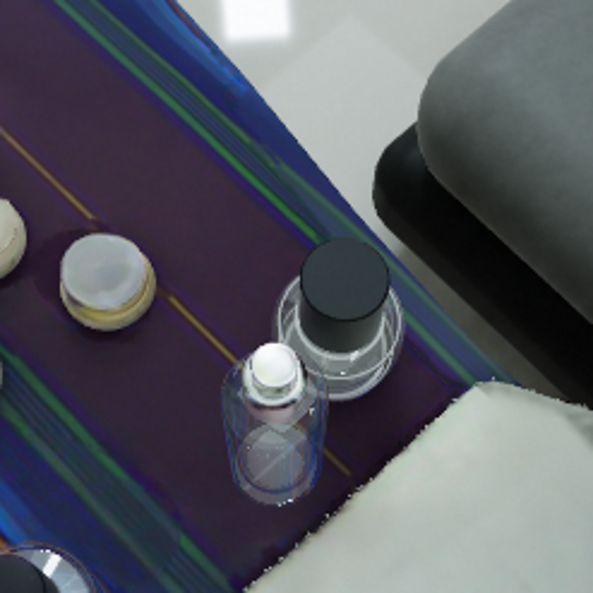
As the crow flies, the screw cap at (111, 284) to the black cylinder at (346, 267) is 97 millimetres.
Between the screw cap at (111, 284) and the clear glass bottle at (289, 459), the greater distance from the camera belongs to the screw cap.
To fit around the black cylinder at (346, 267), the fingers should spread 27 millimetres.
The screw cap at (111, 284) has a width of 34 millimetres.
